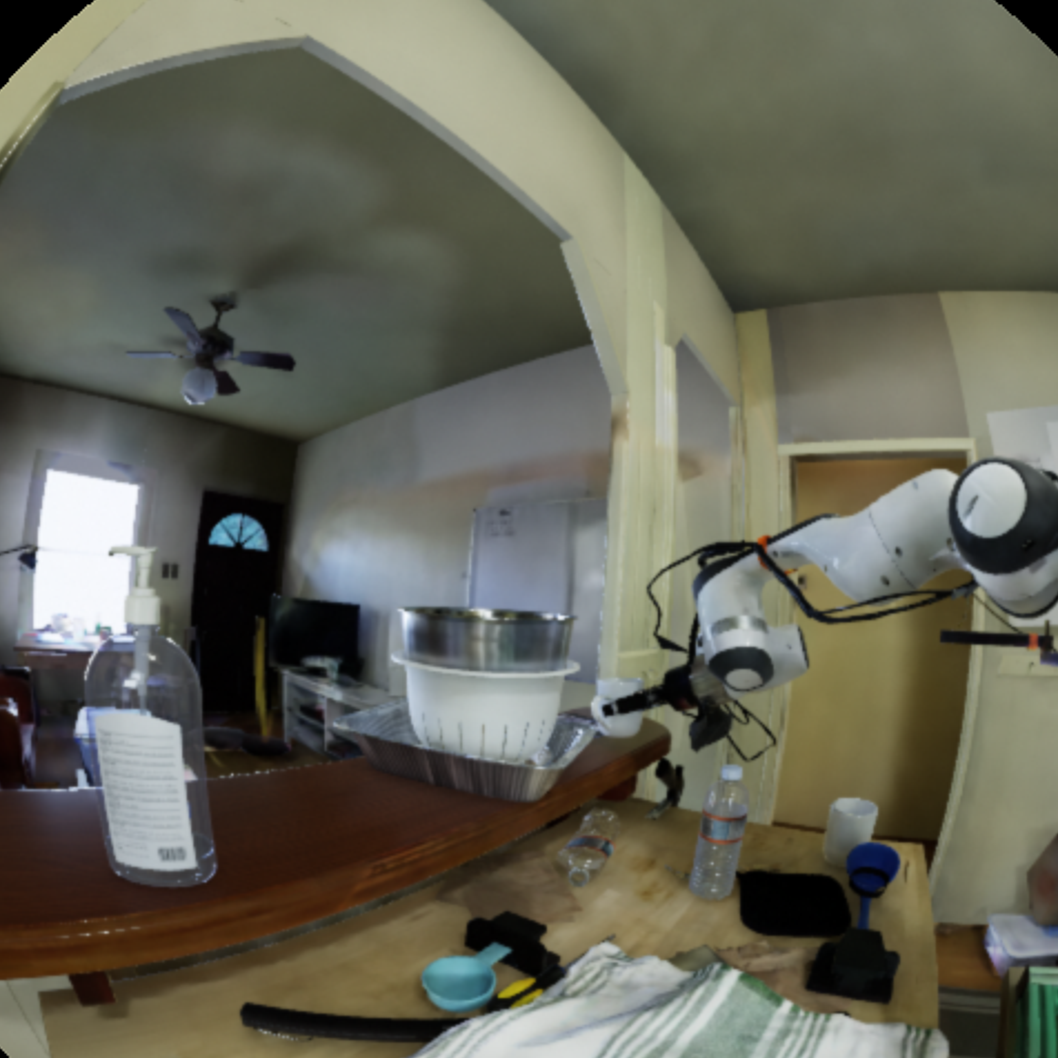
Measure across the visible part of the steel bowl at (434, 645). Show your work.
Real size ~ 21.7 cm
Edge pixels: (402, 636), (568, 644)
Size in the image = sqrt((568 - 402)**2 + (644 - 636)**2) = 166 px
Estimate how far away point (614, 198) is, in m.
1.132
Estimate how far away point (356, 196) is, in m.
1.425
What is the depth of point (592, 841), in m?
0.665
